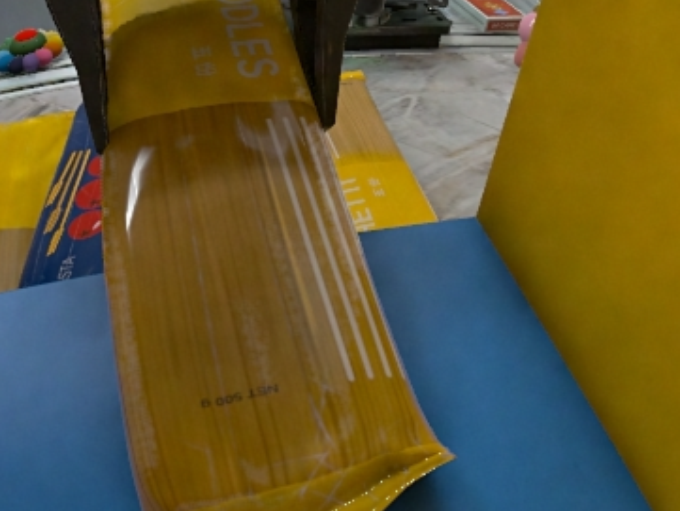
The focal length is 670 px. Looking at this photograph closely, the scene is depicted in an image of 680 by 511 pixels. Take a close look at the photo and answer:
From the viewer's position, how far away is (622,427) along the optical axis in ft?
0.57

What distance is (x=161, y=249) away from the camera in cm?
18.8

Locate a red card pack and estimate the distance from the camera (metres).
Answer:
(485, 6), 0.731 metres

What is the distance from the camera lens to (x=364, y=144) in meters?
0.48

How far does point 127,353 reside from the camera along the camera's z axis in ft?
0.56

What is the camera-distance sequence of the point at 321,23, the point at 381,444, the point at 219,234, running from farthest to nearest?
the point at 321,23
the point at 219,234
the point at 381,444

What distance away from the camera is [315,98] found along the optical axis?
0.807 feet

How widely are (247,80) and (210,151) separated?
4.1 cm

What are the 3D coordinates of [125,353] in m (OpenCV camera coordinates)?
(-0.057, 0.024, 0.171)

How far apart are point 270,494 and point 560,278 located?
11.0 centimetres

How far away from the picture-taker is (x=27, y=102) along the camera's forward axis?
0.55 meters

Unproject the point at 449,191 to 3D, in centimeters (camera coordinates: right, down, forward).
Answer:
(8.1, -4.8, 49.7)

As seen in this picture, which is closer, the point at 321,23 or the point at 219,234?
the point at 219,234

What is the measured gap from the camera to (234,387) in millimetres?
164

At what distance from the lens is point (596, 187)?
0.575 feet

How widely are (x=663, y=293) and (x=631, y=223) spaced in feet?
0.07

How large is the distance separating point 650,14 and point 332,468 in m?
0.13

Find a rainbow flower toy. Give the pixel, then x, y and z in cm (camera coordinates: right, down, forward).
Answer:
(14, 57), at (-32.0, -19.3, 58.9)
